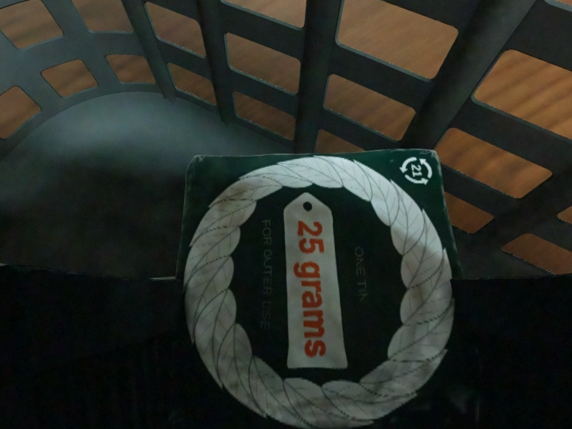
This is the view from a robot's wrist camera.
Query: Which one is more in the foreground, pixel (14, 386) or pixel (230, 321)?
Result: Pixel (14, 386) is closer.
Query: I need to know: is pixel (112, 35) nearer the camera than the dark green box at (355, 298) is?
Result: nope
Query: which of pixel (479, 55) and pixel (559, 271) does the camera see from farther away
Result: Pixel (559, 271) is more distant.
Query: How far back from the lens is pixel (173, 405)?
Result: It's roughly 6.1 centimeters from the lens.
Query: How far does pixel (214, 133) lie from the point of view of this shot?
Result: Estimated at 14.7 centimeters.
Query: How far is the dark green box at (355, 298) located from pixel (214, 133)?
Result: ~10.8 centimeters
